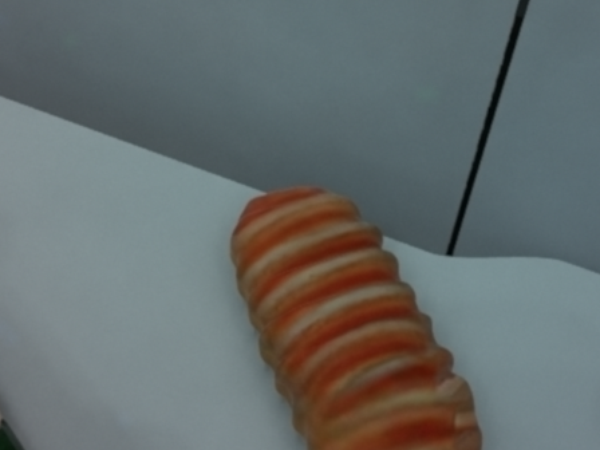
- Is the surface at (227,289) or the orange ridged bread near (397,398) the nearer one? Use a full sentence.
- Looking at the surface at (227,289) and the orange ridged bread near (397,398), what sits nearer the lens is the orange ridged bread near (397,398).
- Is the surface at (283,12) or the surface at (343,189) the nearer one? Use a full sentence.
- Looking at the surface at (283,12) and the surface at (343,189), what sits nearer the lens is the surface at (283,12).
- Is the surface at (567,310) or the surface at (433,406) the nearer one? Use a full sentence.
- Looking at the surface at (567,310) and the surface at (433,406), what sits nearer the lens is the surface at (433,406).
